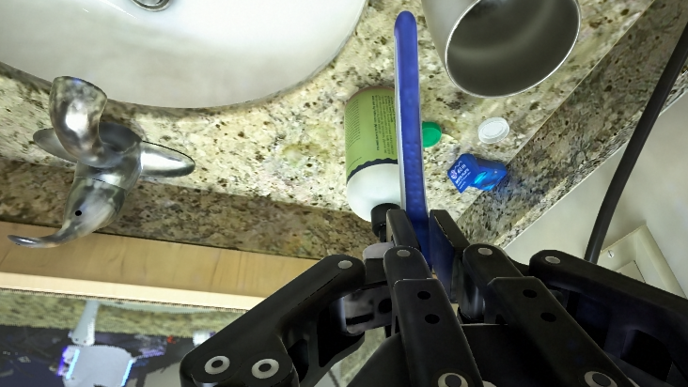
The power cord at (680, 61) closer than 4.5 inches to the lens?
no
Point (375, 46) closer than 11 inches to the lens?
no
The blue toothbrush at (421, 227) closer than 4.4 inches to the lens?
no
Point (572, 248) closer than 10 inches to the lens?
no
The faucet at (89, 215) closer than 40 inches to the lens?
yes
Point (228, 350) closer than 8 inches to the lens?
yes
